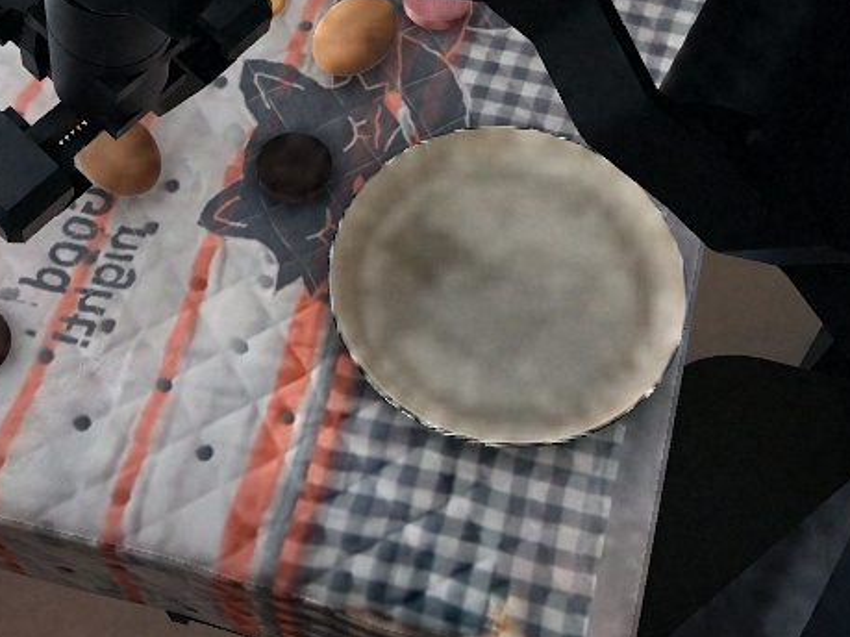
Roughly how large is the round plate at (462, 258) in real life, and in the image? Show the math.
Real size: about 19.7 cm
Opposite edges: (327, 287), (686, 287)
Size in pixels = 686 - 327 = 359 px
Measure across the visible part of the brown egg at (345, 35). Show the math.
Real size: about 5.0 cm
Opposite edges: (315, 35), (397, 35)
Size in pixels = 397 - 315 = 82 px
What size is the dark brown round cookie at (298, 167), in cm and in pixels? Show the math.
Real size: about 4.5 cm
Opposite edges: (256, 167), (333, 167)
Size in pixels = 333 - 256 = 77 px
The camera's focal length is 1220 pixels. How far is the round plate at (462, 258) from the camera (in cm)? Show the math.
Distance from the camera = focal length * real size / size in pixels = 1220 * 19.7 / 359 = 66.9 cm
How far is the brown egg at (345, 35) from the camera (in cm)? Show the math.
Distance from the camera = focal length * real size / size in pixels = 1220 * 5.0 / 82 = 74.4 cm
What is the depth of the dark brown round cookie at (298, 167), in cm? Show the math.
Distance from the camera = focal length * real size / size in pixels = 1220 * 4.5 / 77 = 71.3 cm
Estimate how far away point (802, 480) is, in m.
1.208
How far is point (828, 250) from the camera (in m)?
0.381
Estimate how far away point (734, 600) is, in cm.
87.3
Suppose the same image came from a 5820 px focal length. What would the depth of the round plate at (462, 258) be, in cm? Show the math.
Distance from the camera = focal length * real size / size in pixels = 5820 * 19.7 / 359 = 319.4 cm
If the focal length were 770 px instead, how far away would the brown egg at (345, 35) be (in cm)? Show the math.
Distance from the camera = focal length * real size / size in pixels = 770 * 5.0 / 82 = 47.0 cm
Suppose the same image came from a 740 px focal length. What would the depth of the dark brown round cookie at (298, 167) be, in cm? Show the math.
Distance from the camera = focal length * real size / size in pixels = 740 * 4.5 / 77 = 43.2 cm
